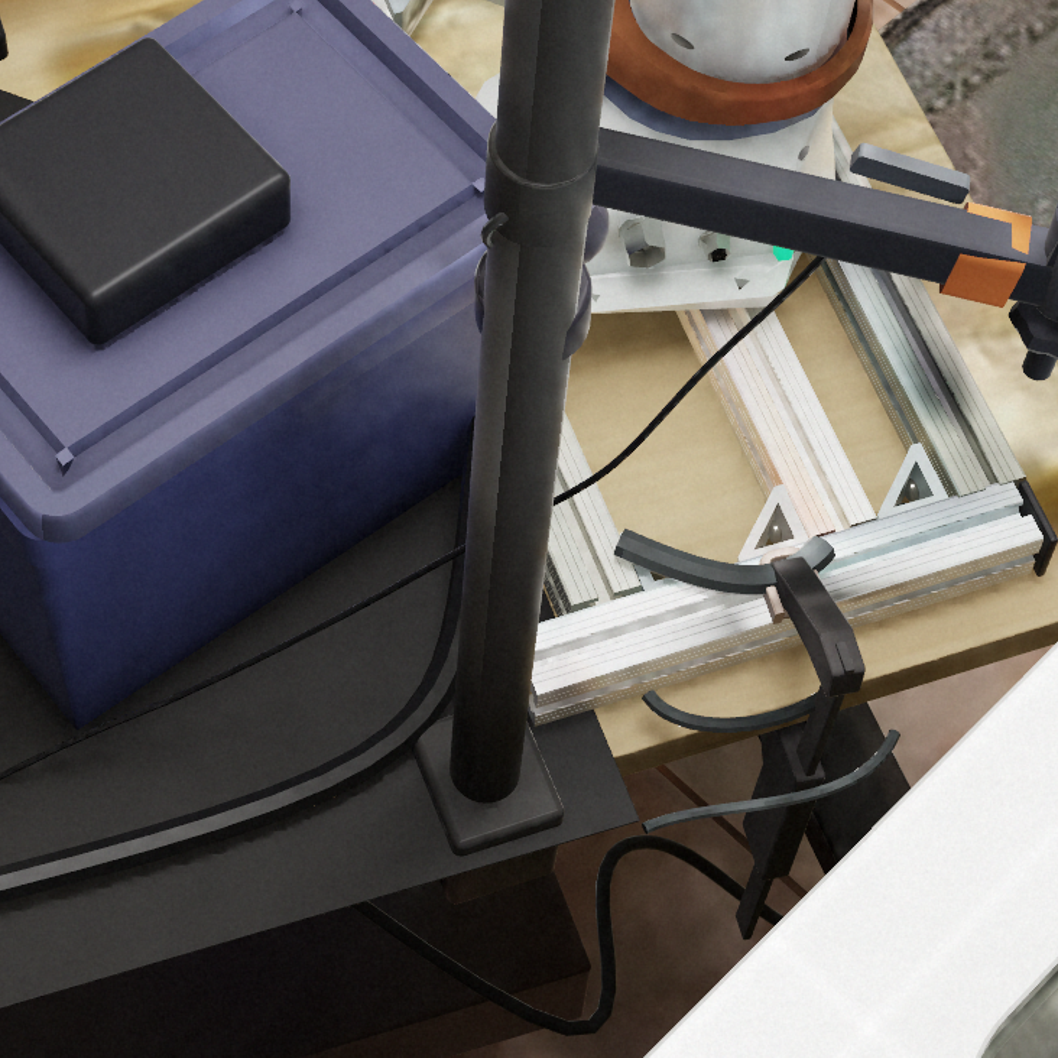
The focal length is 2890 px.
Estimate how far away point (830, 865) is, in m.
2.02
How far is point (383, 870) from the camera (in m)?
1.41
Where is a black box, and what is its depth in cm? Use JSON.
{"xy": [164, 169], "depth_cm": 131.0}
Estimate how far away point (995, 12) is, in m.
2.59
